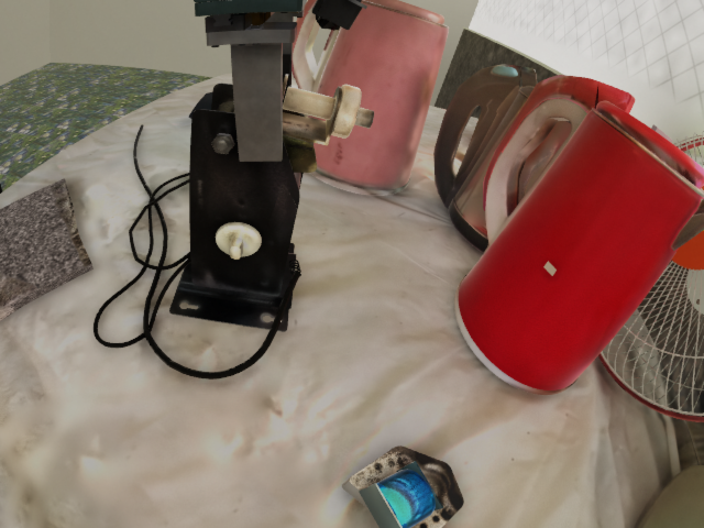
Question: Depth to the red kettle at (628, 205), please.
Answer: About 7.8 inches

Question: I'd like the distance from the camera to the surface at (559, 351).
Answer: About 10.5 inches

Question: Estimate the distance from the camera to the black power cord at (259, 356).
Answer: About 9.3 inches

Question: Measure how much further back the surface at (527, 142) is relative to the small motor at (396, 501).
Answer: About 5.6 inches

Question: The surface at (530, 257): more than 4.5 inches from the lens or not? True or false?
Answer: True

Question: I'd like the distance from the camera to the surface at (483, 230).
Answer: About 17.2 inches

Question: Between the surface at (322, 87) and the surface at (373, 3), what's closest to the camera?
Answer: The surface at (373, 3)

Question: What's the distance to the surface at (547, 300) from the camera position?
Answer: About 10.2 inches

